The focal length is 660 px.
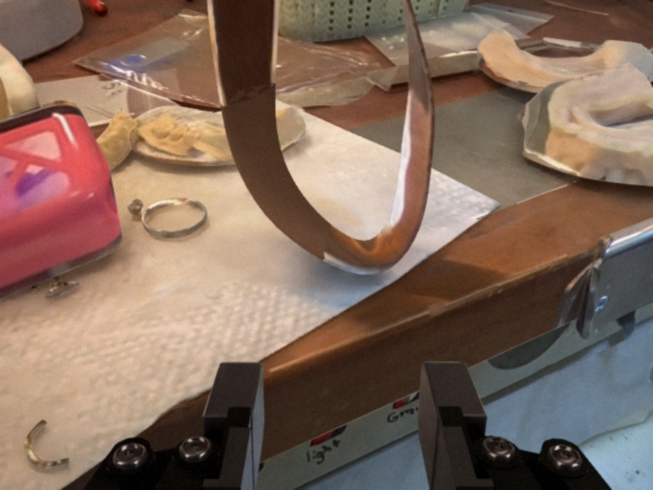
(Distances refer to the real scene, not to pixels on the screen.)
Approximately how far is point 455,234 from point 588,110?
9.1cm

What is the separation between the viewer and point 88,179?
18.8 centimetres

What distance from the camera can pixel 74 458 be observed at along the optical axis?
154mm

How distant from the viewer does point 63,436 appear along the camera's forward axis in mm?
159

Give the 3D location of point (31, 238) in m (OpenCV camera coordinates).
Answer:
(-0.086, -0.002, 0.190)

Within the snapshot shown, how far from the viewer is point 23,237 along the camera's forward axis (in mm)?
189

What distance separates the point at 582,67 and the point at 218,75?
0.745ft

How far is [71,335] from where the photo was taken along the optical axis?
18.7 cm

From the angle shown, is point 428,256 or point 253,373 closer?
point 253,373

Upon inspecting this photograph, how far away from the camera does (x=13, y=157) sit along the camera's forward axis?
0.635 feet

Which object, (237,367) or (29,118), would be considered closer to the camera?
(237,367)

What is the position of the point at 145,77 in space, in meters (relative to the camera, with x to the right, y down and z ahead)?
(-0.093, -0.086, 0.337)

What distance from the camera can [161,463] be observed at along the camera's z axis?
105 mm

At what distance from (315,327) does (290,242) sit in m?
0.042

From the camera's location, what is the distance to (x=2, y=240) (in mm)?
186

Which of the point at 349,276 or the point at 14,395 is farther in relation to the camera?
the point at 349,276

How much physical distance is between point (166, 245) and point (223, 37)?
0.077 metres
